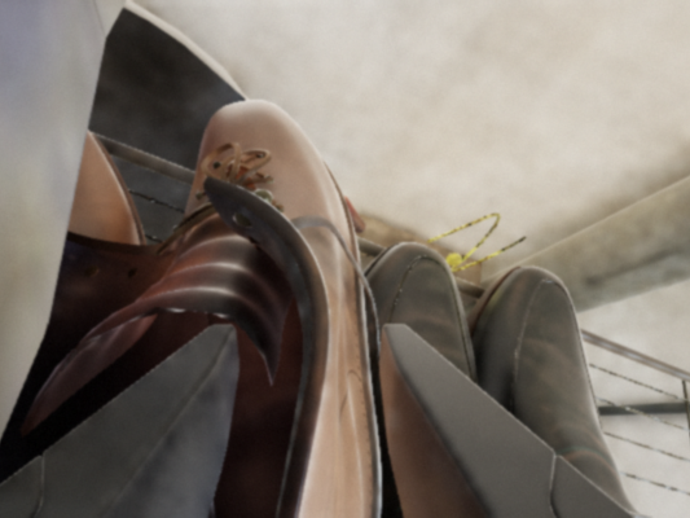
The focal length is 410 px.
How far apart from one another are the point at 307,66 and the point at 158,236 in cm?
30.3

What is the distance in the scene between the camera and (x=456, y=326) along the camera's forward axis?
28.1cm

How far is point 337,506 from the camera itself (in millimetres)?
125

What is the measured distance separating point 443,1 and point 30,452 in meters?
0.465

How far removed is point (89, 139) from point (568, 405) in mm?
349

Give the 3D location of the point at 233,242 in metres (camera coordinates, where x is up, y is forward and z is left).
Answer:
(0.006, 0.149, 0.042)

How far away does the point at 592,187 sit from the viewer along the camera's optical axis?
23.17 inches

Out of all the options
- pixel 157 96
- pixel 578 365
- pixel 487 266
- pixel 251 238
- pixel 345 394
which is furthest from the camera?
pixel 487 266

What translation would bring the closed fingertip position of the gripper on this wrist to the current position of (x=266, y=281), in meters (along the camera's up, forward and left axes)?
(0.009, 0.056, 0.019)

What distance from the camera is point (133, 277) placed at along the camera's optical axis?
13.4cm

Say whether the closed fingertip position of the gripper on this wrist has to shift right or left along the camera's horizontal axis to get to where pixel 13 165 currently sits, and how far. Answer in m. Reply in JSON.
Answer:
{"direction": "left", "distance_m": 0.034}

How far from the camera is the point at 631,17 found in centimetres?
39.1

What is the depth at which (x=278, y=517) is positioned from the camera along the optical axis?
0.064 metres

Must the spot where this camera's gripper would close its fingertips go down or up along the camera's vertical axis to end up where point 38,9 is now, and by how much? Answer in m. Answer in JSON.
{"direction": "up", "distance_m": 0.051}

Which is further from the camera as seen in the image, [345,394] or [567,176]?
[567,176]

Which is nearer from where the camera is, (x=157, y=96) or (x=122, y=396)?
(x=122, y=396)

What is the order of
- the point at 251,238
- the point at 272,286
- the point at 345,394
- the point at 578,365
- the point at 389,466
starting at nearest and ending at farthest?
1. the point at 251,238
2. the point at 272,286
3. the point at 345,394
4. the point at 389,466
5. the point at 578,365

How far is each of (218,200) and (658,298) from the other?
719 millimetres

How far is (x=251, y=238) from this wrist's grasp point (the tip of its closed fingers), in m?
0.046

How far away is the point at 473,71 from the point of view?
46.5 centimetres

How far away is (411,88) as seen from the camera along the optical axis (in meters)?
0.499

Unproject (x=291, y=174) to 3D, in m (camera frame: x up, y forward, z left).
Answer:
(0.045, 0.215, 0.029)

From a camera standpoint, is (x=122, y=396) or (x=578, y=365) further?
(x=578, y=365)

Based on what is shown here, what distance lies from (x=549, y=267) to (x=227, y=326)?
66.2cm

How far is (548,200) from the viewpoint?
0.628m

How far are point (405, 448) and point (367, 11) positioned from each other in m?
0.465

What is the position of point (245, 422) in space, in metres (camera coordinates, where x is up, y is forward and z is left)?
(-0.081, 0.199, 0.050)
